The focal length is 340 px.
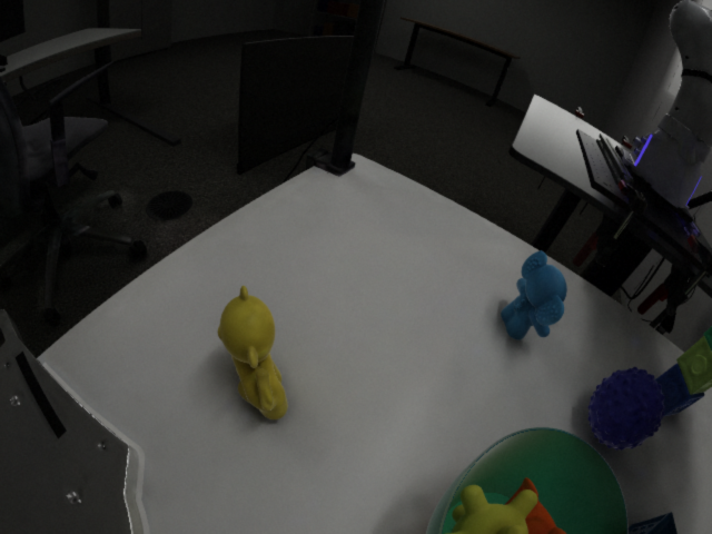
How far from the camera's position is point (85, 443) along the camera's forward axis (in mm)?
162

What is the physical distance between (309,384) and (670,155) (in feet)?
2.27

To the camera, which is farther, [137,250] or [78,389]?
[137,250]

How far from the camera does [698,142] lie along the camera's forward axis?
0.35 m

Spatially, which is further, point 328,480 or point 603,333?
point 603,333

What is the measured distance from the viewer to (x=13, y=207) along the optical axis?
626 millimetres

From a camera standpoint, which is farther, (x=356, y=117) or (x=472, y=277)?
(x=356, y=117)

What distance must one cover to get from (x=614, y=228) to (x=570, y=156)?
18.6 cm

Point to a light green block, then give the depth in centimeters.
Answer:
(701, 371), 24.1 centimeters

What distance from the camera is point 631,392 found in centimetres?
22.1

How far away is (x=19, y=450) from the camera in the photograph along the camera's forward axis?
13.5 cm

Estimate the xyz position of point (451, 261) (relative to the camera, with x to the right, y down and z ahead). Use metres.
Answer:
(0.116, -0.006, 0.403)

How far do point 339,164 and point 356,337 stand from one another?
0.28 meters

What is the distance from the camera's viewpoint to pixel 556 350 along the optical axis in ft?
1.10

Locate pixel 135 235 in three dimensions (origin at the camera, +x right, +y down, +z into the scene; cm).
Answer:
(-87.9, -12.6, 114.4)

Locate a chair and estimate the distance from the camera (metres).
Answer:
[58,140], 0.657 metres

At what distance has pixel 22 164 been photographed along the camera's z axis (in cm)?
58.8

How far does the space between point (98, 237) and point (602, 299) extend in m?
1.40

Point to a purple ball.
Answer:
(623, 395)

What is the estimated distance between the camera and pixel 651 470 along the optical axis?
232mm
